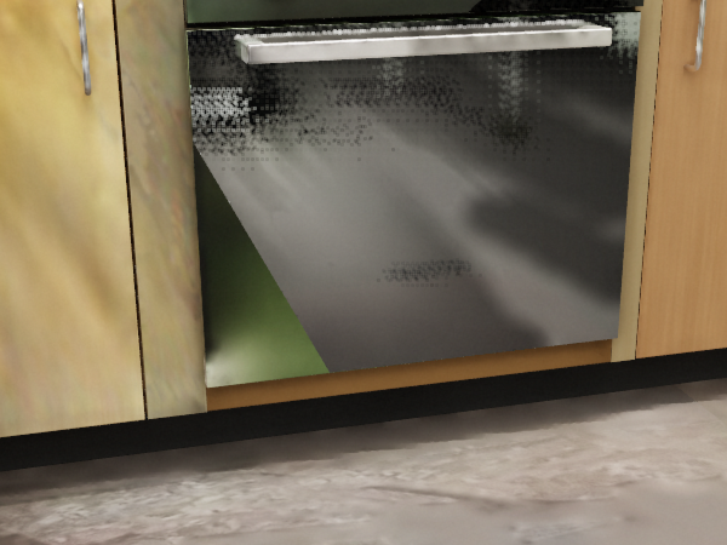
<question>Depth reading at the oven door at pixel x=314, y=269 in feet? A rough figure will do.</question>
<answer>~5 feet</answer>
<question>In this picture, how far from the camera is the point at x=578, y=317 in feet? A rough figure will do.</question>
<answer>~5 feet</answer>
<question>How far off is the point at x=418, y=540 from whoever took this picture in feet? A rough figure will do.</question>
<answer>~5 feet</answer>
